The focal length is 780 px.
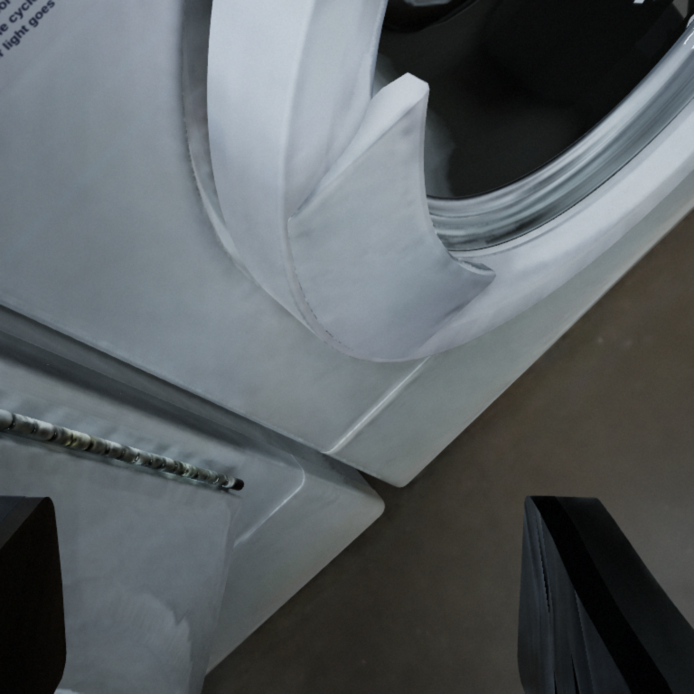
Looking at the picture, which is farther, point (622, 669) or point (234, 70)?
point (234, 70)

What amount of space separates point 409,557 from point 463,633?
98 millimetres

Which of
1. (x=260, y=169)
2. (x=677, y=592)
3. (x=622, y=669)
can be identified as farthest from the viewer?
(x=677, y=592)

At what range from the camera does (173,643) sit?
440 millimetres

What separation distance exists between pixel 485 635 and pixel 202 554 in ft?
1.611

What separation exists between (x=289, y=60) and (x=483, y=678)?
760 mm

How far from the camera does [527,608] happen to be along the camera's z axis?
80 mm

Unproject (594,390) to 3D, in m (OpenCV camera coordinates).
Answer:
(0.278, 0.049, 0.874)

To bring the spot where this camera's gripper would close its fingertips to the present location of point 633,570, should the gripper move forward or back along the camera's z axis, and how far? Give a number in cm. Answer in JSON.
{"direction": "back", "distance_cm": 2.1}

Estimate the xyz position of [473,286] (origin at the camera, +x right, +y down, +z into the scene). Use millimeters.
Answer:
(67, -32, 415)

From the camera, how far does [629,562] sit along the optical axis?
6.5 centimetres

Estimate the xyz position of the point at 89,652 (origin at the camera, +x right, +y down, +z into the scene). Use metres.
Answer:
(-0.122, 0.145, 0.368)

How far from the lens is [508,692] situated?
0.814m

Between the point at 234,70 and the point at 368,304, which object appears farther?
the point at 368,304

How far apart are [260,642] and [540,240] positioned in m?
0.620

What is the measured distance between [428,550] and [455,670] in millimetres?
128

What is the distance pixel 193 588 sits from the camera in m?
0.447

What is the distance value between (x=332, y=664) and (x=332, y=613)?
0.180ft

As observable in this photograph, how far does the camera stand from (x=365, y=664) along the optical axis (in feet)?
2.836

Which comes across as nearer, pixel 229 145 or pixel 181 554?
pixel 229 145

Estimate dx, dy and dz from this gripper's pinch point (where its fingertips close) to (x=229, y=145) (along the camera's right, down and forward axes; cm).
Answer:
(-3.4, -9.3, 17.8)

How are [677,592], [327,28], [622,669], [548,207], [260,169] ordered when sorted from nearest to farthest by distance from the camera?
[622,669] → [327,28] → [260,169] → [548,207] → [677,592]

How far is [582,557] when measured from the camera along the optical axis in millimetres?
66

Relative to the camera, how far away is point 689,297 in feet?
2.859

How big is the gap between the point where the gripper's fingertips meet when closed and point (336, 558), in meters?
0.852

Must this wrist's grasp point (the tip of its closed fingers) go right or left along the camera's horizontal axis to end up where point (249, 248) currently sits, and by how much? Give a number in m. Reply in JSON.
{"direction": "left", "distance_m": 0.032}

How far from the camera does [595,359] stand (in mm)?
883
